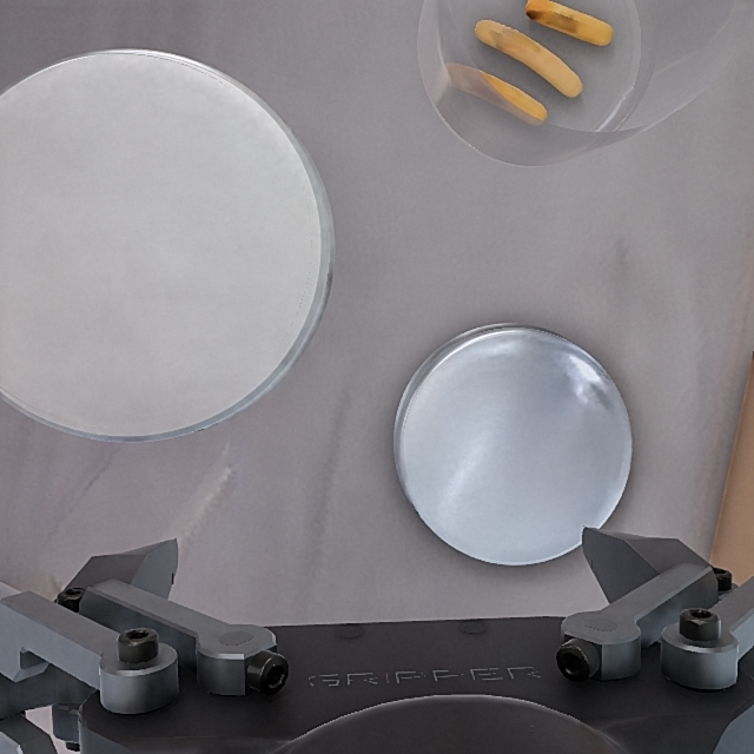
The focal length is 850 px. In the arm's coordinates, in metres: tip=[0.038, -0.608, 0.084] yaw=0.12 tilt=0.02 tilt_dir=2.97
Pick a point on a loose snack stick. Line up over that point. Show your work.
Loose snack stick: pixel (581, 31)
Going straight down, the gripper lands at: (366, 453)
Error right in the picture ≈ 0.084 m
Error up in the picture ≈ 0.161 m
Picture right, in the arm's axes = (cos(yaw), sin(yaw)) = (cos(0.12), sin(0.12)) = (0.993, 0.120)
Picture up, in the arm's axes = (-sin(yaw), cos(yaw)) = (-0.120, 0.993)
Move = error right × picture right + error up × picture up = 0.084 × (0.993, 0.120) + 0.161 × (-0.120, 0.993) = (0.064, 0.170) m
Goal = tip + move = (0.038, -0.608) + (0.064, 0.170) = (0.102, -0.438) m
Length of the move = √(0.064² + 0.170²) = 0.182 m
Lined up before the move (within 0.02 m)? 0.182 ≥ 0.02, so no
